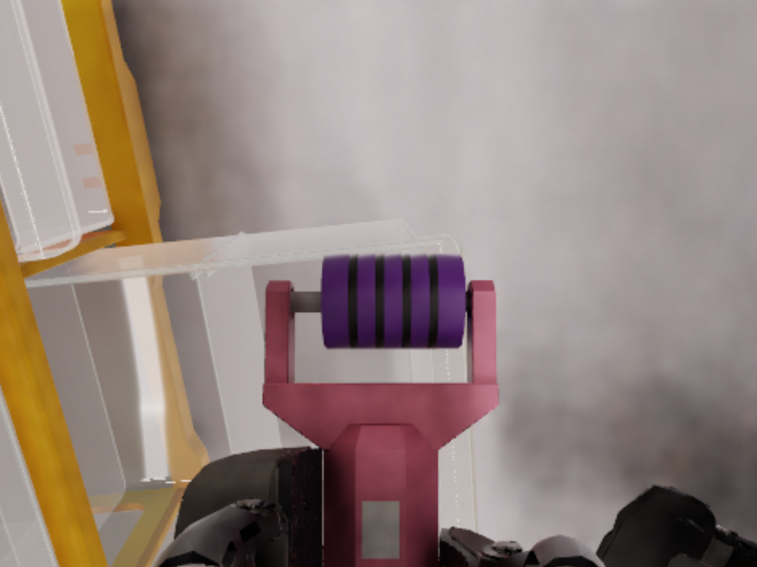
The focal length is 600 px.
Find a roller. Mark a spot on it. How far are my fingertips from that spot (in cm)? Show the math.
Where the fingertips would meet: at (381, 559), depth ≈ 15.2 cm
Roller: at (416, 314), depth ≈ 13.3 cm
Forward = object depth - fingertip depth = 13.3 - 15.2 = -1.9 cm
Right of the fingertips ≈ 0.8 cm
Down from the fingertips ≈ -6.1 cm
Total distance = √(forward² + right² + down²) = √((-1.9)² + 0.8² + (-6.1)²) = 6.4 cm
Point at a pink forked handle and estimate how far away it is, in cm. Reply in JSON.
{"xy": [390, 445], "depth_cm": 12.9}
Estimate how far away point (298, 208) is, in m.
0.268
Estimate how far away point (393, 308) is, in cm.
13.3
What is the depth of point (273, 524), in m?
0.098
